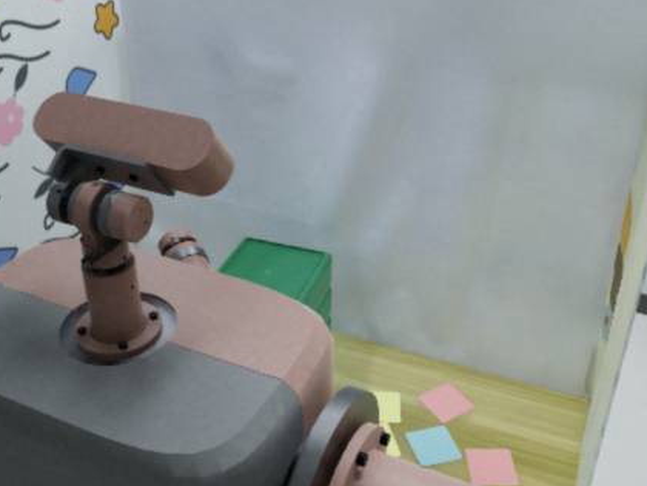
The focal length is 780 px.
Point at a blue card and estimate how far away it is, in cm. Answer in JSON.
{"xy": [439, 446], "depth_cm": 133.9}
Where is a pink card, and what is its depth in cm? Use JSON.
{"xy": [442, 401], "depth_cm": 142.9}
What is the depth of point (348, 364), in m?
1.521
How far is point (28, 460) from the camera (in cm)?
55.5
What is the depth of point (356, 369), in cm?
150.9
